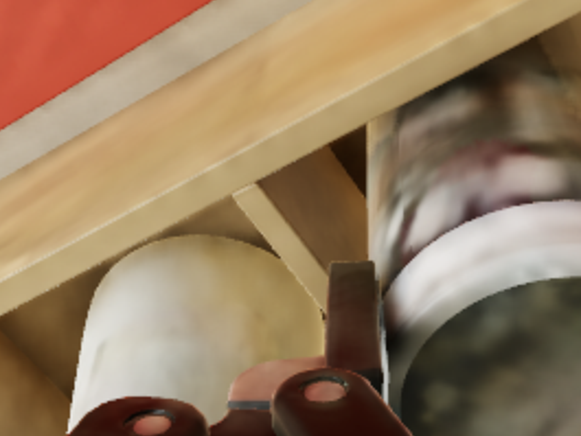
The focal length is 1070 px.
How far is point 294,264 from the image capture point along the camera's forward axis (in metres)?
0.195

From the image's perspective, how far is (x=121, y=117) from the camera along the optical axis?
0.752 ft

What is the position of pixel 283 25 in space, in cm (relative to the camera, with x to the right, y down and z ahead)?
(-0.1, -3.9, 21.4)

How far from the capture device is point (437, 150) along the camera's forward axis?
16.6 centimetres

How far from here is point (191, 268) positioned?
0.770 ft

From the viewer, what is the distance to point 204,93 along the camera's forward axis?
211 mm

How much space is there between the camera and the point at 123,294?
23.6 centimetres

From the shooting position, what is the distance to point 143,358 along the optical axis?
21.6 cm

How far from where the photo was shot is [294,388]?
0.388 feet

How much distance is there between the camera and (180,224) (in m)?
0.244
